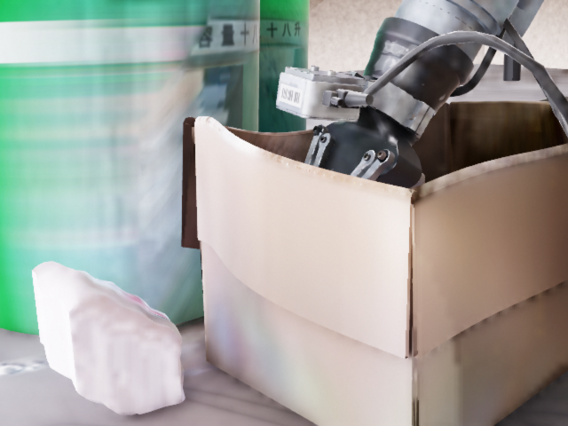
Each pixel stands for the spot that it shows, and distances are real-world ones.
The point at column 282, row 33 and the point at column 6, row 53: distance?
42.3 centimeters
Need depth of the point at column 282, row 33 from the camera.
87.5 centimeters
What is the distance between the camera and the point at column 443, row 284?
36.3 centimeters
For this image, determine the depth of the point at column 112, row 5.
50.2 centimeters
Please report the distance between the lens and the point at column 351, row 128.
52.3 centimeters
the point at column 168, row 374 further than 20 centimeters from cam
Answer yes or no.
yes
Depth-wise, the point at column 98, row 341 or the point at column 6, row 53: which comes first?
the point at column 98, row 341
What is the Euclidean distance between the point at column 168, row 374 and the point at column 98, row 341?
5.1 centimeters
